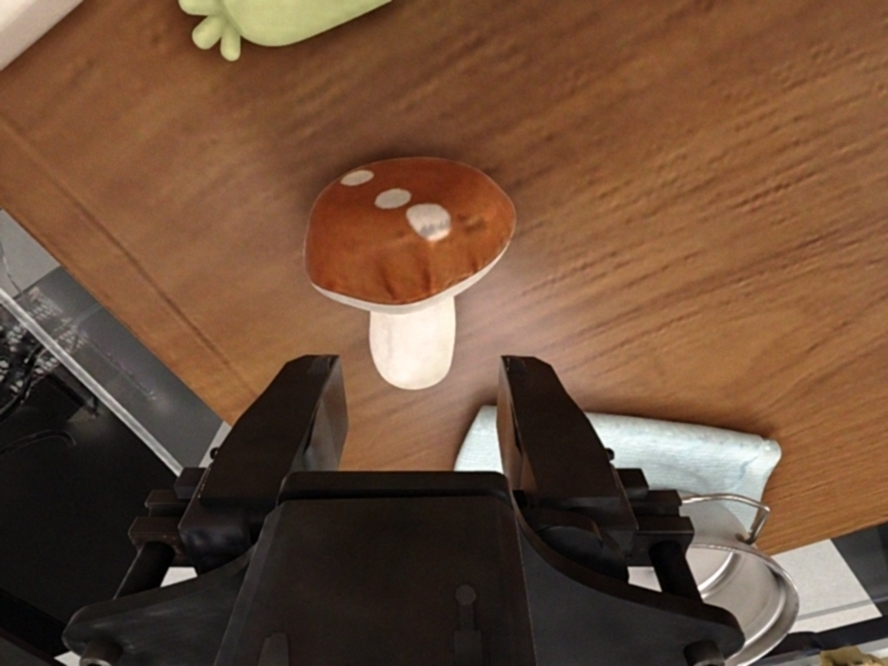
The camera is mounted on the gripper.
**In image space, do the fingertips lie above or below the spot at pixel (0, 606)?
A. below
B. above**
B

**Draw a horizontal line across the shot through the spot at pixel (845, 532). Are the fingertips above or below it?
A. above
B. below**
A

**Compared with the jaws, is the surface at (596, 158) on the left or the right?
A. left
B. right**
B

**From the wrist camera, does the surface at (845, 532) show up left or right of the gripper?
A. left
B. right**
B

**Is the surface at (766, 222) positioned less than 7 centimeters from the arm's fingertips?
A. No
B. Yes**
A

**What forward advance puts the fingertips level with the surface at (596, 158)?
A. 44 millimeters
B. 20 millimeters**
A

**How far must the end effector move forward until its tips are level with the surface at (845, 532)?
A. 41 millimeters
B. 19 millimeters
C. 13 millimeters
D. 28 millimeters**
A

